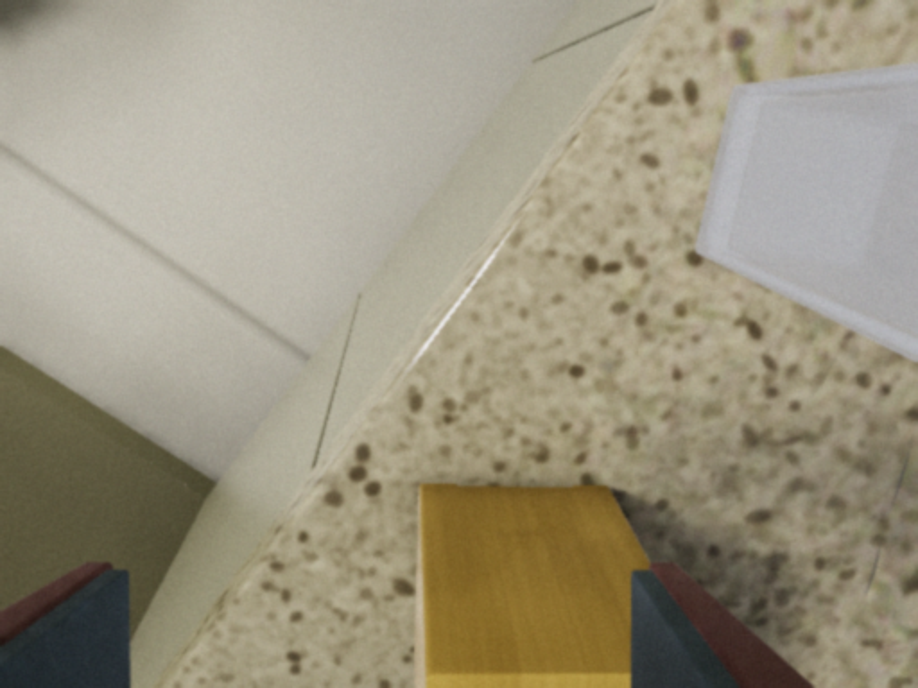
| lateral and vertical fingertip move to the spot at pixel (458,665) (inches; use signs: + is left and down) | [-0.5, +2.2] |
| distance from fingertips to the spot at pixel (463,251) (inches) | 17.1 |
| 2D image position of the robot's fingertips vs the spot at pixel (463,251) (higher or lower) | lower |
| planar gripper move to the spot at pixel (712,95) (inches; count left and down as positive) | [-4.5, -5.4] |
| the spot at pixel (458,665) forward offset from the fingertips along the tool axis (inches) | 4.2 |
